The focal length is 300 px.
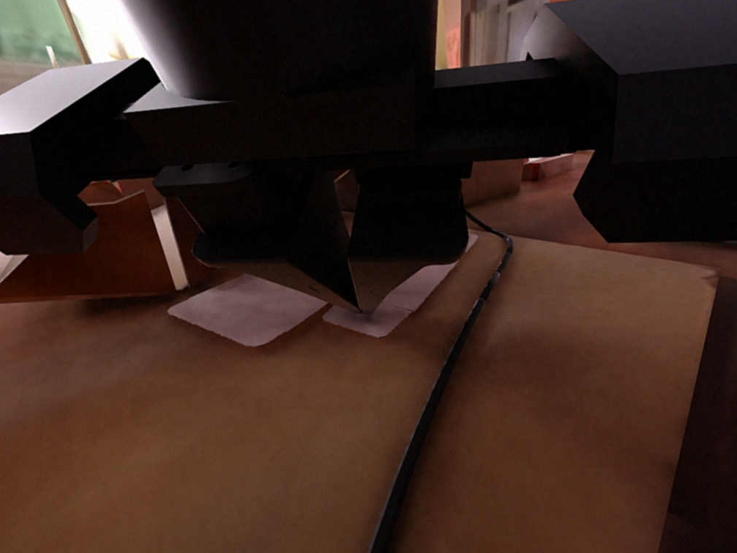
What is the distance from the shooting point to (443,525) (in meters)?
0.065

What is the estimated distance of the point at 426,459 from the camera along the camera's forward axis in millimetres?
79

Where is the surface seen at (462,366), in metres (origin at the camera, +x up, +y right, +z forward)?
(-0.034, 0.035, 0.111)

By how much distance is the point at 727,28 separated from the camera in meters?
0.051

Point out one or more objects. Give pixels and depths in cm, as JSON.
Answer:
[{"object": "black cable", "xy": [437, 390], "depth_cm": 9.6}]

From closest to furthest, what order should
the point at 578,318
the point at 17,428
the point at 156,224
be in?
the point at 17,428 → the point at 578,318 → the point at 156,224

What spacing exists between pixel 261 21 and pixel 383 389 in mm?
98

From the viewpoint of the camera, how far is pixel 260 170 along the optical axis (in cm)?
6.7

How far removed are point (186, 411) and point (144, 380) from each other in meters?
0.031

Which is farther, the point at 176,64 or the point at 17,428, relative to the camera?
the point at 17,428

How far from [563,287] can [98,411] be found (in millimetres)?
212

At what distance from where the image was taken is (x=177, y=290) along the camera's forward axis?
0.609 feet

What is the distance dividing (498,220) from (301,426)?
301 mm

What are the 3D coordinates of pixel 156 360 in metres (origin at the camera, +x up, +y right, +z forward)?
(-0.036, -0.090, 0.127)

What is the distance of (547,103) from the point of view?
0.065 metres

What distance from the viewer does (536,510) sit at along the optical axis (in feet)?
0.219

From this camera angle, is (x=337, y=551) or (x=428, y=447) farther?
(x=428, y=447)

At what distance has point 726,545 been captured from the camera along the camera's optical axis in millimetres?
63
